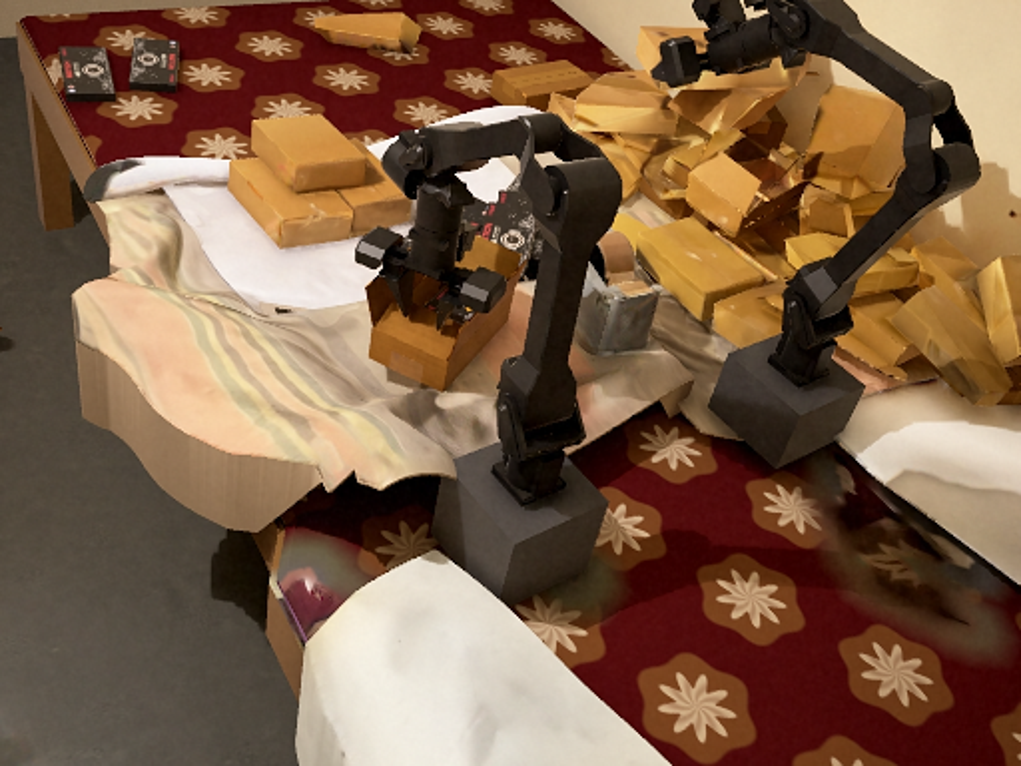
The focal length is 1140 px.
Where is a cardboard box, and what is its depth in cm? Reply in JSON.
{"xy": [968, 350], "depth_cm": 165.1}
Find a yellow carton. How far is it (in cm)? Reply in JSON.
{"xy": [686, 266], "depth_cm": 180.9}
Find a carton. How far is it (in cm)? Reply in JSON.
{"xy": [381, 28], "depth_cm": 237.2}
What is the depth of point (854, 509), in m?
1.574
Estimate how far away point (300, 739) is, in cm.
134.6
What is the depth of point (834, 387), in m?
1.567
